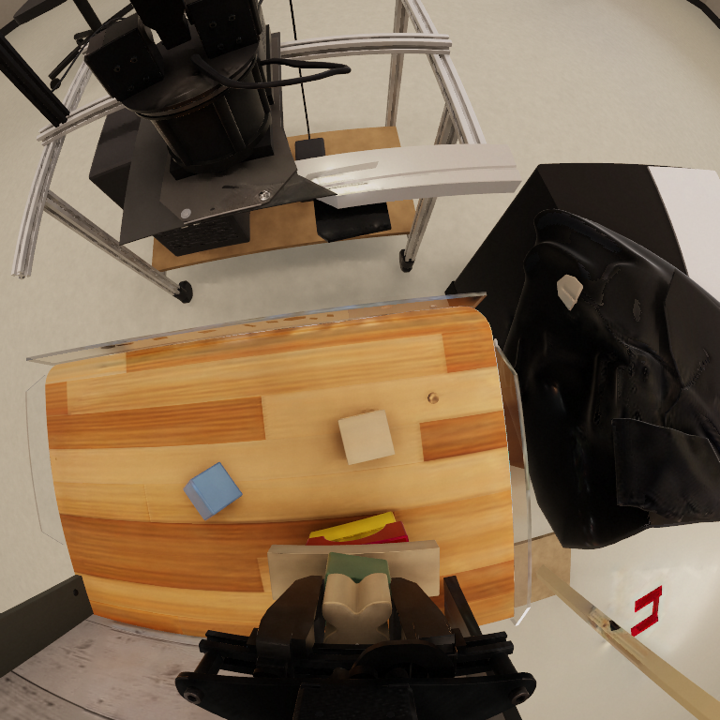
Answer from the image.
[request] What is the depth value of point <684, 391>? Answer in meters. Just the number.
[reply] 0.236
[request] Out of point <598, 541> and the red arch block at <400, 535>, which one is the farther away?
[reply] point <598, 541>
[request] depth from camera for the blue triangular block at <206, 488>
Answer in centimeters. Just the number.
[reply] 22.9
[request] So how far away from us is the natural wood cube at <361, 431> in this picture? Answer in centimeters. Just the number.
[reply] 22.1
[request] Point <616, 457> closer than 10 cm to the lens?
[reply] no
